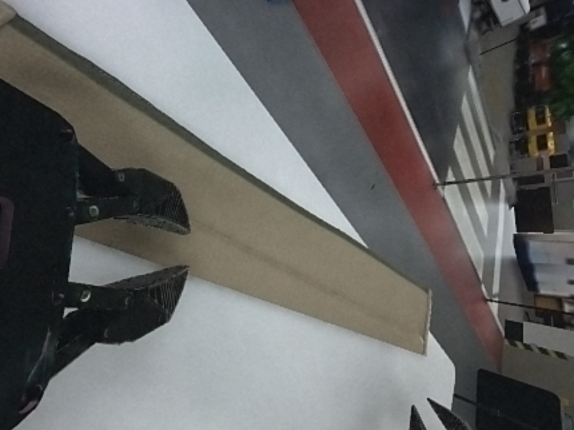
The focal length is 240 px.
Query: Can you tell me which is farther away, the spot at (331, 206) or the spot at (158, 422)?
Result: spot at (331, 206)
Query: is the spot at (111, 59) more distant from the lens than the spot at (242, 102)
Reply YES or NO.
Result: NO
Query: Find the distance between the spot at (417, 342) and the camera. (Unit: m) Leave out the unit.
Result: 0.533
Query: If I drew a straight line from the spot at (331, 206) to the spot at (242, 102), how long would it be, in m? Leave out the unit.
Result: 0.192
